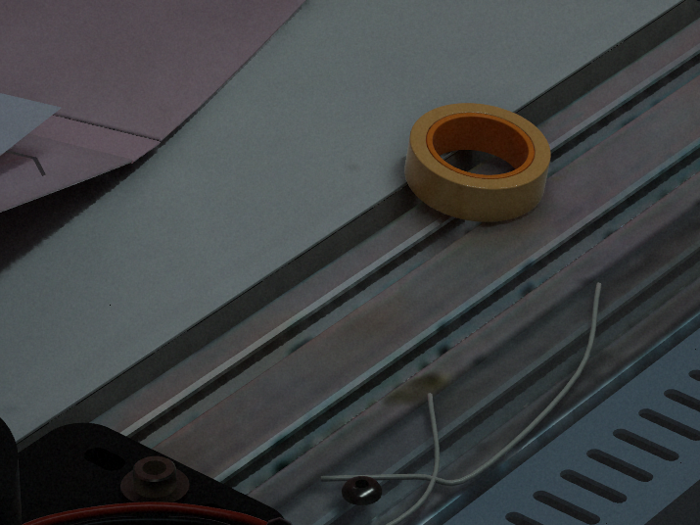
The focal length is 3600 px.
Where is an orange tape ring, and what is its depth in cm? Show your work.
Position in the image: (457, 201)
Edge pixels: (407, 149), (547, 175)
Size in the image = sqrt((547 - 407)**2 + (175 - 149)**2) = 142 px
True size ~ 3.8 cm
Distance = focal length * true size / size in the image = 3600 * 3.8 / 142 = 96.3 cm
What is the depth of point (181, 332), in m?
0.91
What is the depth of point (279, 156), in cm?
98.0
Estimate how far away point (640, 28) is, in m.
1.04
